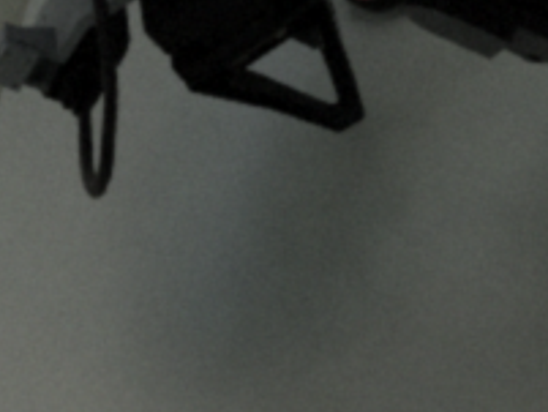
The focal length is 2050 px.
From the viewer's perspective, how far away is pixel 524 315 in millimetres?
806

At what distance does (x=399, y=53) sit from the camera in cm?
93.7

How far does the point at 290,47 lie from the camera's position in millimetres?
1005

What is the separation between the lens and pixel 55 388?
1031mm

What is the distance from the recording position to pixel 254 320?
3.058 feet

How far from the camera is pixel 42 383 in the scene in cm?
104.3

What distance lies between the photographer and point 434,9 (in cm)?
70.3

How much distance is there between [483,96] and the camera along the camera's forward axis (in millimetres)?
880

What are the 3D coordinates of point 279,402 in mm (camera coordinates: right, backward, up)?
(2, -894, -85)

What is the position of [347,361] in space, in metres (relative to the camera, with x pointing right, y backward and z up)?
(0.031, -0.872, -0.065)

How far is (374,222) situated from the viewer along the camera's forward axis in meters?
0.898
